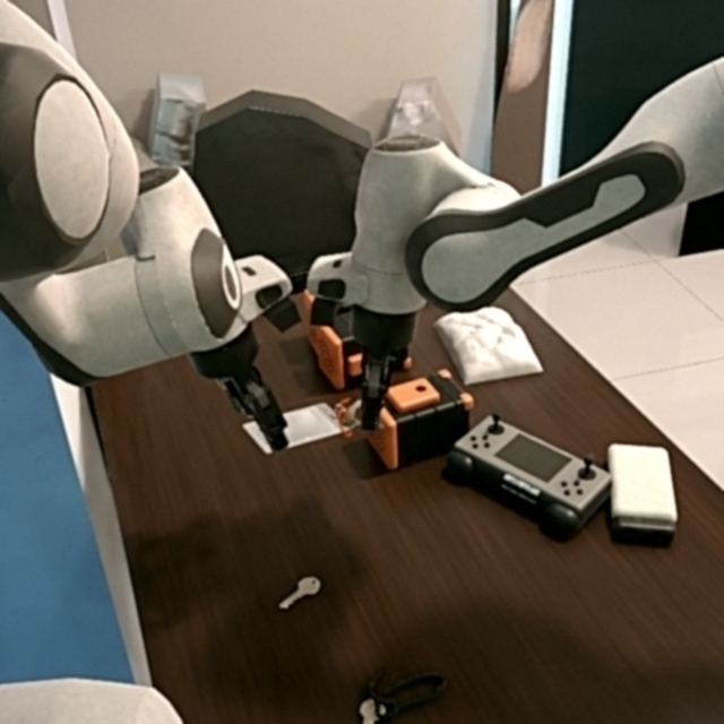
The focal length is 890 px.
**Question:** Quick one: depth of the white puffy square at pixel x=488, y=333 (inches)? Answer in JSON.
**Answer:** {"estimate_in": 54.8}

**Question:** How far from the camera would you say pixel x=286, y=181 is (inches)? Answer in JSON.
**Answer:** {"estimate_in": 99.5}

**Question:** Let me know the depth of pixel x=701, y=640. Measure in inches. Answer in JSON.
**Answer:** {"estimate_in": 37.7}

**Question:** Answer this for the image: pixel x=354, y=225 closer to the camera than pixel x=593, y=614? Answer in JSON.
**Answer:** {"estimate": false}

